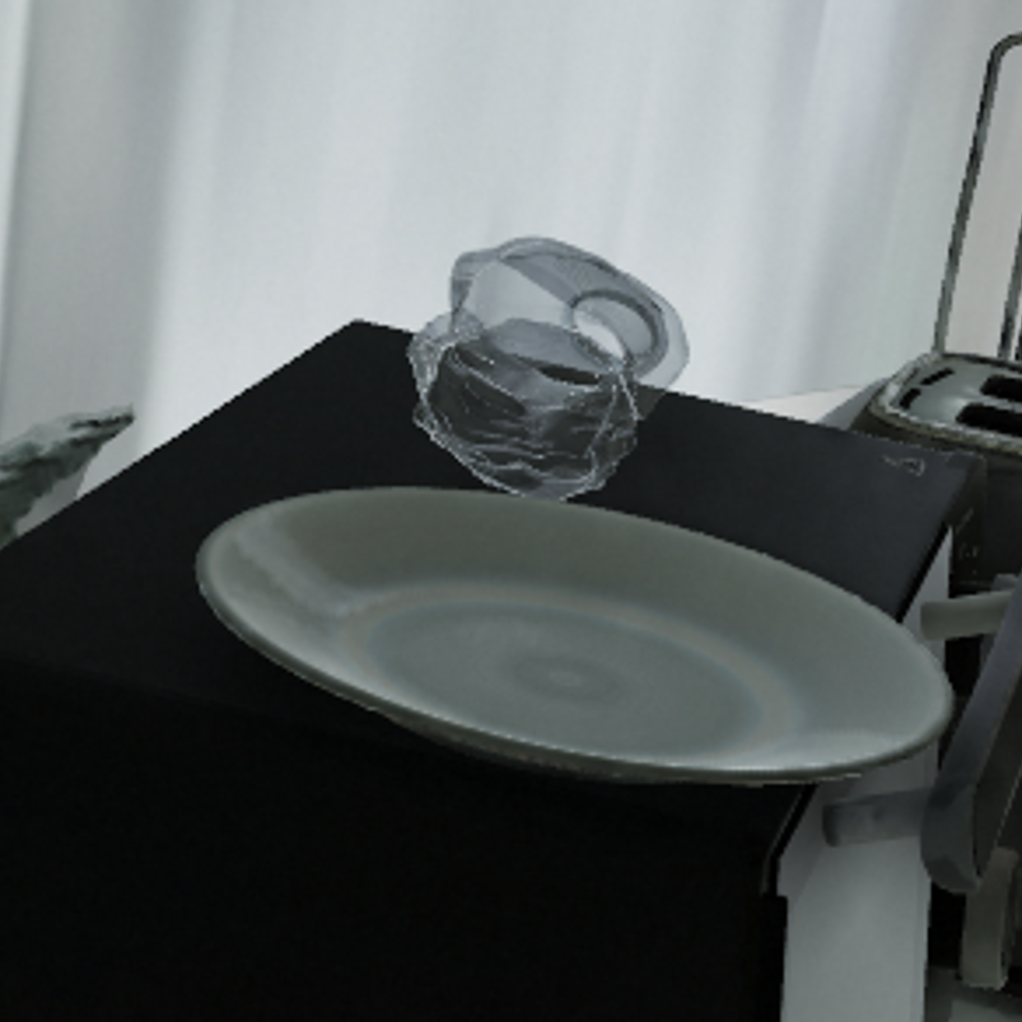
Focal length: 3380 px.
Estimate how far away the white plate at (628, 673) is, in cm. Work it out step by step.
Actual size ≈ 17.0 cm
Edges: (196, 578), (955, 704)
Size in pixels = √((955 − 196)² + (704 − 578)²) = 769 px
Depth = focal length × actual size / size in pixels = 3380 × 17.0 / 769 = 74.7 cm
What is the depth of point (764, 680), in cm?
78.6
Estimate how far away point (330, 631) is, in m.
0.755
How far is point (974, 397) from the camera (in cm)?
119.2
